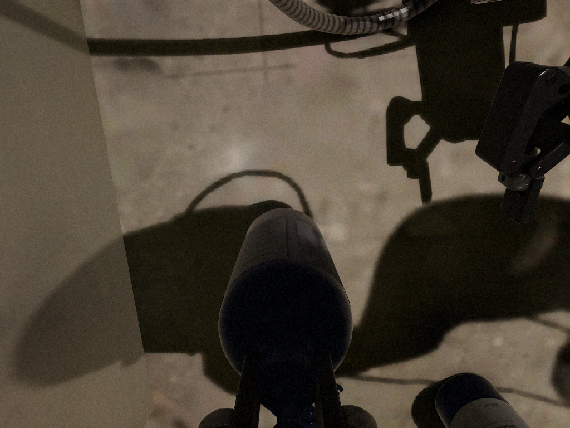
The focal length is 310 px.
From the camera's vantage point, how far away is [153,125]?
310 mm

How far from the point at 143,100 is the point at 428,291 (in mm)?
361

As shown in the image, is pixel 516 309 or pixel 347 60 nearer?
pixel 347 60

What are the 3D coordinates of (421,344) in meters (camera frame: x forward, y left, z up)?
(0.351, -0.156, -0.149)

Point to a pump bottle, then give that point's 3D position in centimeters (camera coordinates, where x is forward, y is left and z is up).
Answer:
[299,268], at (15.0, -0.7, -2.7)

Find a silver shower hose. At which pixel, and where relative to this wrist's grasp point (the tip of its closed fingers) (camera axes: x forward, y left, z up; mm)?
[296, 7], offset (72, -7, 207)

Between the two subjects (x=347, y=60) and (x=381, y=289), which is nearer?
(x=347, y=60)

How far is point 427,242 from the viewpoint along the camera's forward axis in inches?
12.90

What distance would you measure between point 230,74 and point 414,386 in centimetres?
40.3

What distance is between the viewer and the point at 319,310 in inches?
5.50

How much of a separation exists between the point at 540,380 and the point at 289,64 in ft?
1.489

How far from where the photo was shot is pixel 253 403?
104 mm

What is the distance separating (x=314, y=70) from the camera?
0.975 ft

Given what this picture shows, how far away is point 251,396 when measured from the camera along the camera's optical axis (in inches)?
4.21

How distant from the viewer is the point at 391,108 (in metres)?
0.302

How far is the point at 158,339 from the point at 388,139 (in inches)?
13.34

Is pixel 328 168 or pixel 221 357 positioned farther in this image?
pixel 221 357

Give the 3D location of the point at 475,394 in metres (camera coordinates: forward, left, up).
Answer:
(0.325, -0.202, -0.192)

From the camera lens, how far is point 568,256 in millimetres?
328
